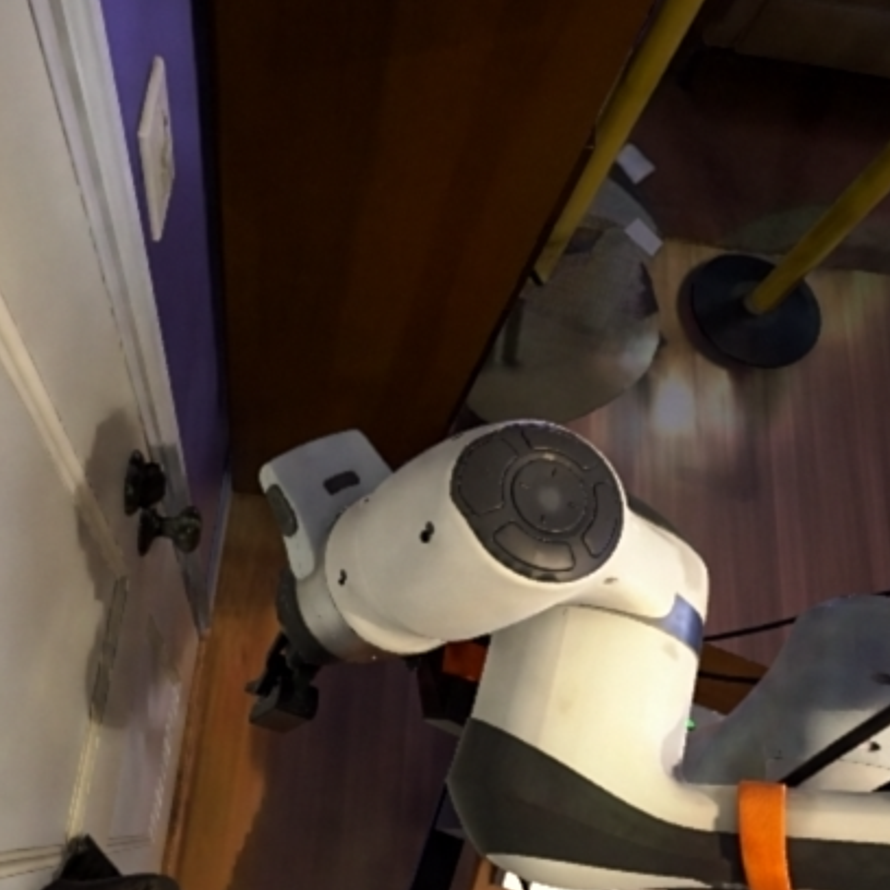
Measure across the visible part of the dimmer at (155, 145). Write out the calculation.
True span ≈ 12.4 cm
Edge pixels: (149, 83), (163, 228)
Apparent span = √((163 − 149)² + (228 − 83)²) = 146 px
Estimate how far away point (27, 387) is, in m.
0.484
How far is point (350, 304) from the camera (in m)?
1.172
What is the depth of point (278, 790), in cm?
169.6
